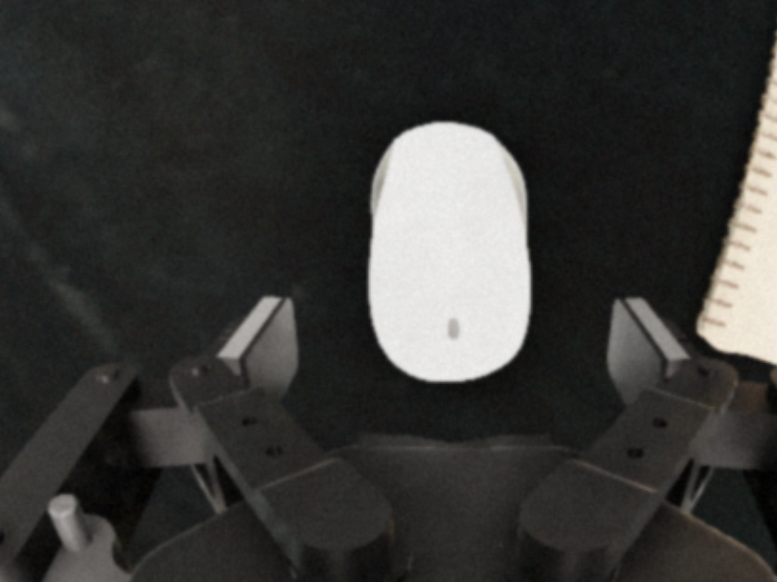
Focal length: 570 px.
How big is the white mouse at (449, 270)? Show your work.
True size ~ 10.0 cm
Edge pixels: (449, 122), (449, 381)
Size in the image = 381 - 122 = 259 px
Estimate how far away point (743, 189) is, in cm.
22.5
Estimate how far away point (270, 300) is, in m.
0.140
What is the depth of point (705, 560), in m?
0.057
